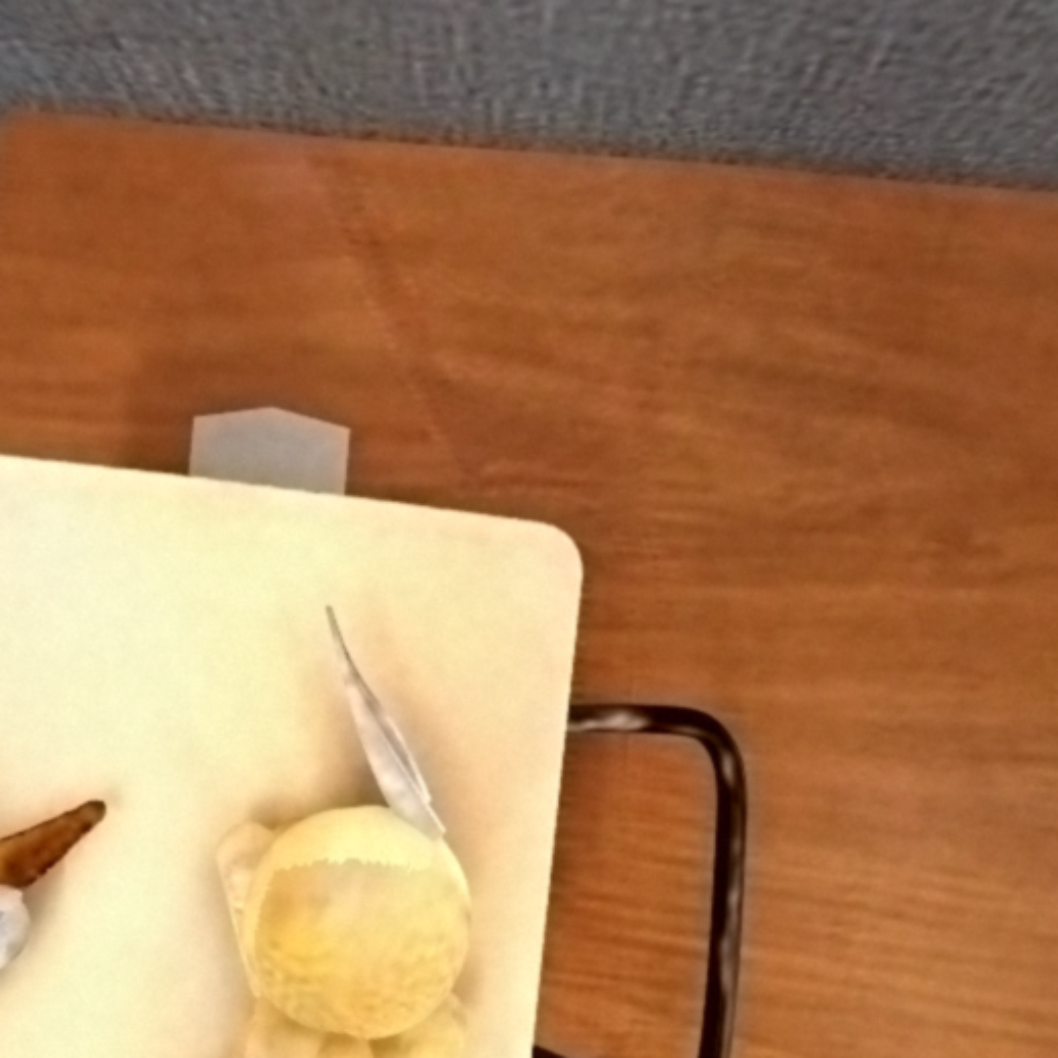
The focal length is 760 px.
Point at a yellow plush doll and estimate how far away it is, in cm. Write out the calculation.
Location: (363, 932)
Endpoints: (242, 959), (456, 979)
Span in pixels = √((456 − 242)² + (979 − 959)²) = 215 px
Actual span ≈ 2.9 cm
Depth = focal length × actual span ÷ span in pixels = 760 × 2.9 ÷ 215 = 10.3 cm
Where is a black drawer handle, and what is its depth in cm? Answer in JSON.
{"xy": [712, 736], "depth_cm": 18.7}
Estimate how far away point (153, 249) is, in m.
0.244
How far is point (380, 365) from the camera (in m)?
0.241
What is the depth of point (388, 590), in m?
0.134
